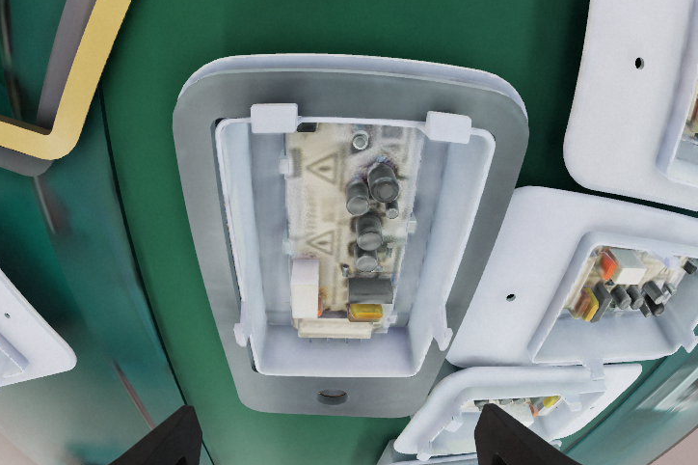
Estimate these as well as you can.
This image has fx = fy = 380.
**Question:** Left or right of the claw is the grey gasket seen at 371,394?
**Answer:** Right

**Question:** Tool tip moves 2 inches along its heading. Still short of the spot at pixel 365,61 afterwards?
**Answer:** Nope

**Question:** Is the target, the spot at pixel 2,45, left or right of where the fingers are?
**Answer:** Left

